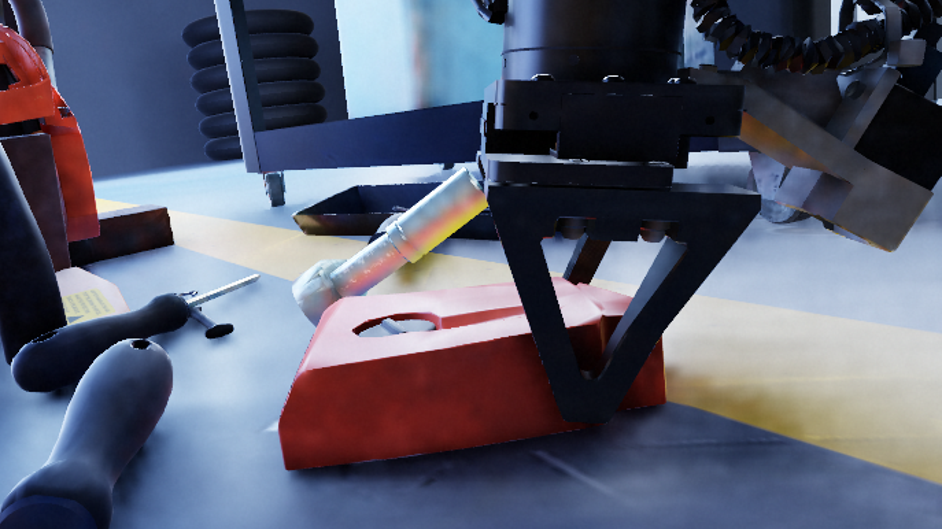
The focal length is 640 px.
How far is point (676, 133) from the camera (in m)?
0.166
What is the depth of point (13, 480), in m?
0.217
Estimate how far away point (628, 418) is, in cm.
20.4
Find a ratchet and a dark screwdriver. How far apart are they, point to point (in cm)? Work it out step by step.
Ratchet: at (324, 291), depth ≈ 29.9 cm
Dark screwdriver: at (74, 510), depth ≈ 15.6 cm
Difference in the image plane ≈ 5.7 cm
Depth difference = 29.9 - 15.6 = 14.3 cm
Distance = √(difference in the image plane² + depth difference²) = √(5.7² + 14.3²) = 15.4 cm
